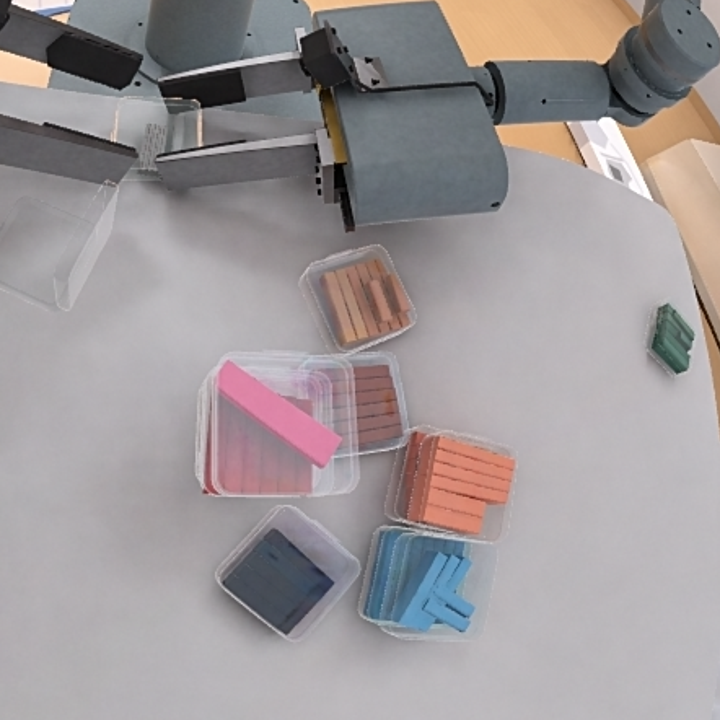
is the spot at (461, 393) nearer to camera compared to the clear container located at (52, 245)
Answer:
no
How far away does the spot at (427, 235) sit from the point where this was shot in inches?
Answer:
13.4 inches
What's the z-distance of the spot at (647, 678) from the camera in inches?
Answer:
12.7 inches
quick q: the spot at (80, 538) under 4 inches from the cam?
Answer:
no
Distance, the spot at (647, 678) to the clear container located at (52, 245) in inches?
Answer:
20.7 inches
Give an estimate of the distance between the spot at (35, 8) and the spot at (427, 235). (in inches)
Answer:
57.4 inches
please estimate depth for the spot at (35, 8)
(in inches)
Answer:
39.1 inches
What's the depth of the spot at (74, 719) in this frame in inches?
Answer:
7.3 inches
